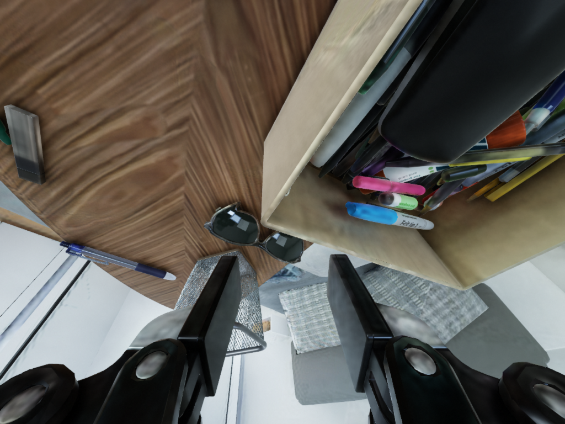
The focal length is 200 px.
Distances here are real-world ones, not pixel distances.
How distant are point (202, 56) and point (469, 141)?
17.8 centimetres

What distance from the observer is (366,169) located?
0.501ft

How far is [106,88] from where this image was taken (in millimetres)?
148

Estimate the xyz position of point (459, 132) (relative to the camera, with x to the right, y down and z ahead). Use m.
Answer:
(0.094, -0.042, 0.104)

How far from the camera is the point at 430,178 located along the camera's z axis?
0.180 m

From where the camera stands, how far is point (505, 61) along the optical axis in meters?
0.081

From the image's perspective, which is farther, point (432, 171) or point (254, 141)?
point (254, 141)

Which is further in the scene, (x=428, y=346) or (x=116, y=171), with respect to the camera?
(x=116, y=171)

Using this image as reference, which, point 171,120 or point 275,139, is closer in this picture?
point 275,139

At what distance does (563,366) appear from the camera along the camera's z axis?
92.0 centimetres

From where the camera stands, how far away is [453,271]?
0.614 ft

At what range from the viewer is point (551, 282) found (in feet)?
3.357

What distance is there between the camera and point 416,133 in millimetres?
106

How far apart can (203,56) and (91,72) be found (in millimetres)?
81

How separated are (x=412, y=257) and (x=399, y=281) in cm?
96.2

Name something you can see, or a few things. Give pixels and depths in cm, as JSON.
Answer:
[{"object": "sunglasses", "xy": [248, 224], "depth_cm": 23.1}, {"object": "long yellow pencil", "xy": [516, 179], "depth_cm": 15.7}, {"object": "pen", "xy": [116, 260], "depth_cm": 27.0}, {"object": "mesh container", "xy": [234, 353], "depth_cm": 25.9}]

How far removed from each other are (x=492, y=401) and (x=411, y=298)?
1125mm

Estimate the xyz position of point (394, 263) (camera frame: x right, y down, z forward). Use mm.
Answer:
(82, 38, 145)
